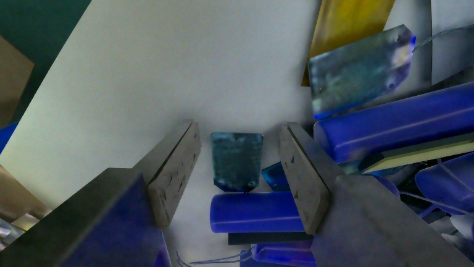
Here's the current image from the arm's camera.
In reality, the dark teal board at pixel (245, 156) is one inch wide.
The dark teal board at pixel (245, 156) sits three inches from the camera.
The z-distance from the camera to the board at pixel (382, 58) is two inches.
